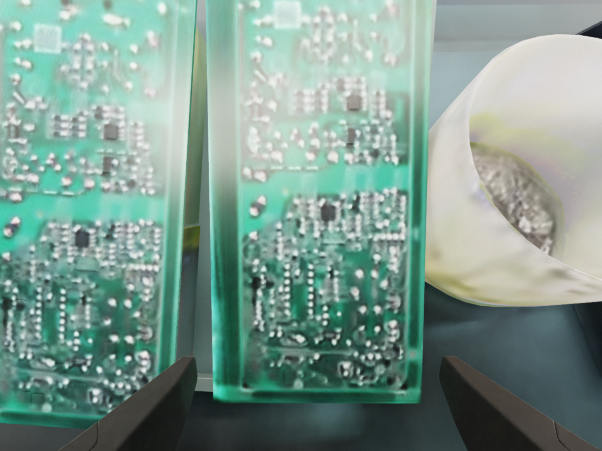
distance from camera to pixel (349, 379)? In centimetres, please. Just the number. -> 12.6
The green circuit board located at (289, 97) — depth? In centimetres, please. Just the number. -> 11.9
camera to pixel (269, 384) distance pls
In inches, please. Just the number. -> 4.9
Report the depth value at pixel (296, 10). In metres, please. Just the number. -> 0.117
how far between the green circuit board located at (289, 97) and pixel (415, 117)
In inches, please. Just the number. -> 1.9
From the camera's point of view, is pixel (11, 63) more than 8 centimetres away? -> yes
